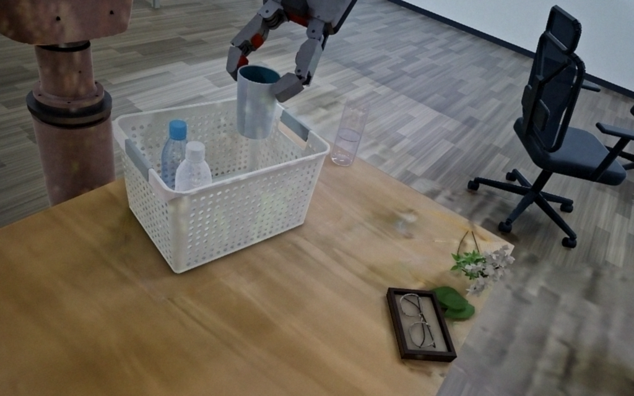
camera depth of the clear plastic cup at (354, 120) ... 114.8 centimetres
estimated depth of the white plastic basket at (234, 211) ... 81.5 centimetres
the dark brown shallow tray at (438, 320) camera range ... 85.6 centimetres
